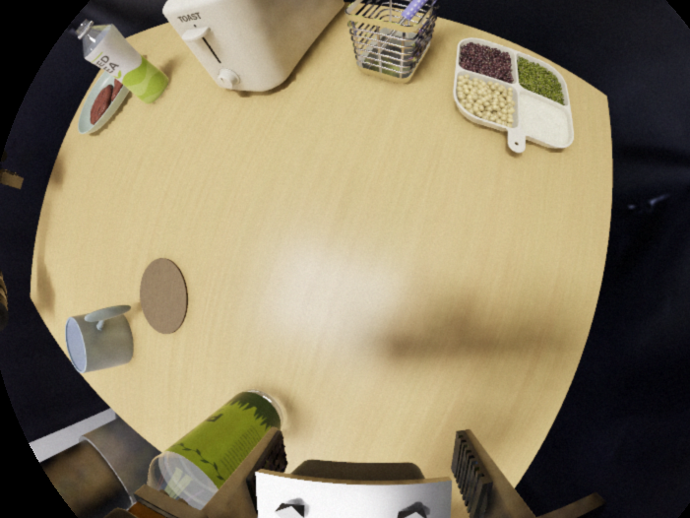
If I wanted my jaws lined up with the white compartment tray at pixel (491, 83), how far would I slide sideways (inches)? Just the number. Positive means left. -5.7
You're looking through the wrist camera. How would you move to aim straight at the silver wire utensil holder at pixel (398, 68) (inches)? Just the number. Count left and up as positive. (-1.2, 13.6)
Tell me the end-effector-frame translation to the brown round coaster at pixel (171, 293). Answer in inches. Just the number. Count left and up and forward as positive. (10.3, 2.2, 6.7)
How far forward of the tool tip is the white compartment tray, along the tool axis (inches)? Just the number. 5.8
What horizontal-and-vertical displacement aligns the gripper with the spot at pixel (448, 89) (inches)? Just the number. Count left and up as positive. (-3.6, 12.4)
